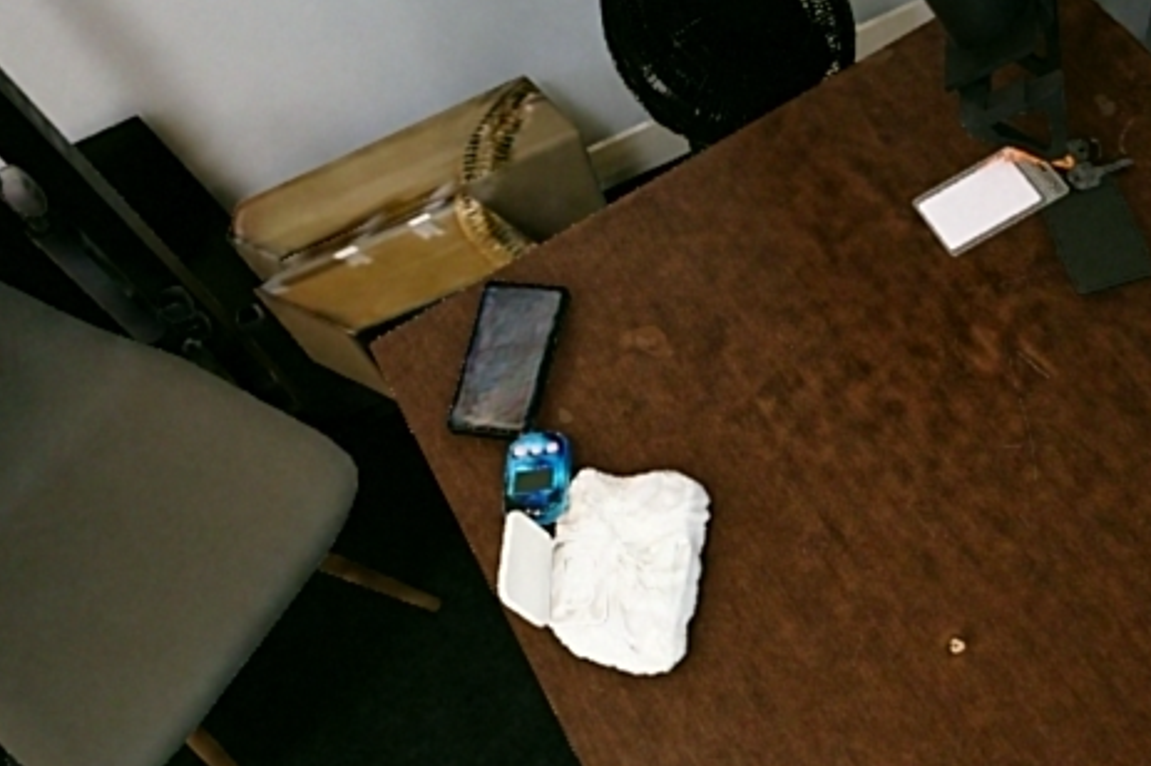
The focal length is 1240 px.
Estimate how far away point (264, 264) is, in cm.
173.3
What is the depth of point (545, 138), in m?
1.676
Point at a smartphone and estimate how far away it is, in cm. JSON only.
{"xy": [520, 381], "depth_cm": 104.2}
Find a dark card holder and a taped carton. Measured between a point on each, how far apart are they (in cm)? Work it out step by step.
Dark card holder: pixel (1085, 217), depth: about 100.7 cm
Taped carton: pixel (398, 180), depth: about 169.7 cm
Gap across the image: about 72.6 cm
Depth gap = 169.7 - 100.7 = 69.0 cm
Straight-line distance = sqrt(gap across the image^2 + depth gap^2) = sqrt(72.6^2 + 69.0^2) = 100.2 cm
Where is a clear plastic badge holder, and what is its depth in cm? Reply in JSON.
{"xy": [968, 197], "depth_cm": 103.9}
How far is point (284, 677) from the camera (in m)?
1.811
